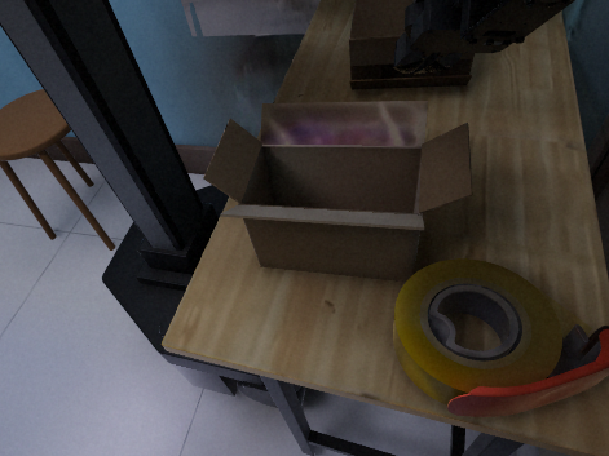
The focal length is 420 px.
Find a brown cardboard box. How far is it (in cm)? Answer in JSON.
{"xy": [304, 164], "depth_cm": 49.0}
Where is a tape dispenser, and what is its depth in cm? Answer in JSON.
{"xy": [529, 333], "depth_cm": 35.6}
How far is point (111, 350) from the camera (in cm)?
135.6
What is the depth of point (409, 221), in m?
0.351
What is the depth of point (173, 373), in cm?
126.5
